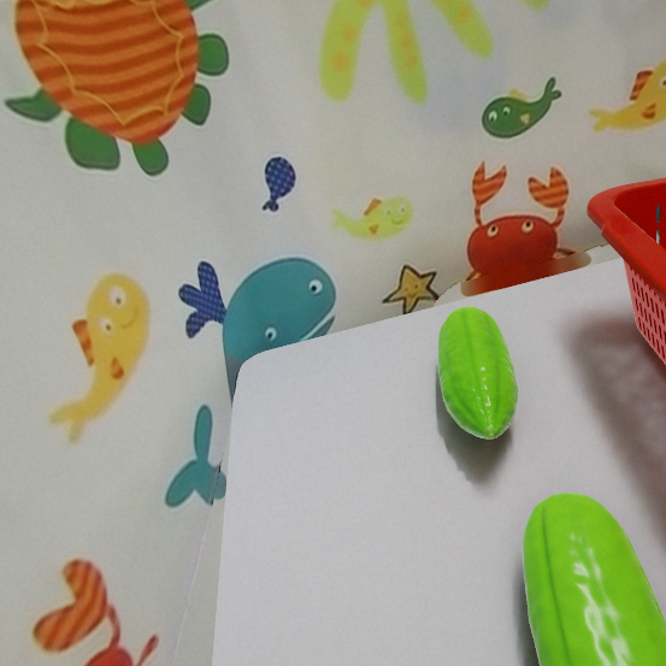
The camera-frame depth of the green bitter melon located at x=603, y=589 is 17.6 cm.
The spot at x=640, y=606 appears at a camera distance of 17.1 cm.
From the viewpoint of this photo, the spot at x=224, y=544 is 29.0 cm away.
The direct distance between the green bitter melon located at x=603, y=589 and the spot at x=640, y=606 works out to 1.2 cm.
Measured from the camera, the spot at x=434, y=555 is 25.3 cm away.
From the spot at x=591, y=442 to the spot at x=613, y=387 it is 5.5 cm.
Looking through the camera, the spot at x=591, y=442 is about 28.6 cm away.
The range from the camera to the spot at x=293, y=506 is 30.1 cm.
